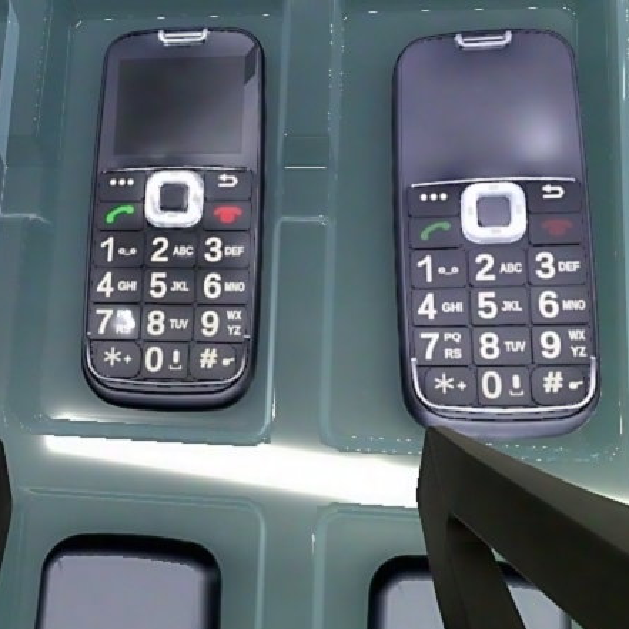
Question: Would the gripper have to move left or right to meet the black keypad phone at column 149, row 257?
[A] right [B] left
Answer: [B] left

Question: Which way is the spot at pixel column 180, row 601 from the fingertips, left or right, and how far, in cm?
Answer: left: 0.9 centimetres

Question: In gripper-forward terms, how far away is the black keypad phone at column 149, row 257 from the tips?
[A] 11.1 centimetres [B] 5.9 centimetres
Answer: [A] 11.1 centimetres

Question: How far is the spot at pixel column 517, row 337 from my fingertips?
[A] 23.7 centimetres [B] 12.0 centimetres
Answer: [B] 12.0 centimetres

Question: How far is the spot at pixel column 402, row 293 from the end effector fingertips?
[A] 7.8 centimetres [B] 15.9 centimetres [C] 11.1 centimetres
Answer: [C] 11.1 centimetres

